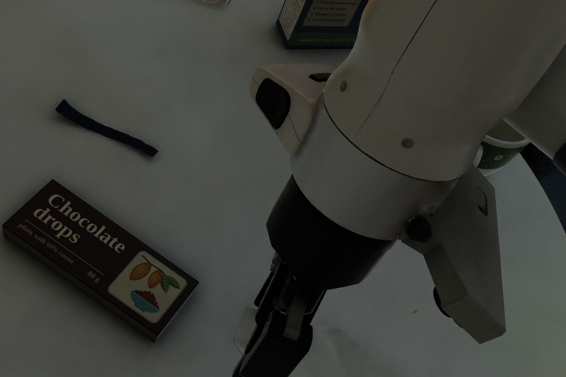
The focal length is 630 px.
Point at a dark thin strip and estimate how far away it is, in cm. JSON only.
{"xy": [111, 132], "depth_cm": 60.6}
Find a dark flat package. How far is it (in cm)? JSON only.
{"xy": [57, 241], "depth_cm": 51.8}
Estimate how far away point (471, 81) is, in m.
0.267
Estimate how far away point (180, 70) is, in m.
0.671
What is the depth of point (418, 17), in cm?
26.3
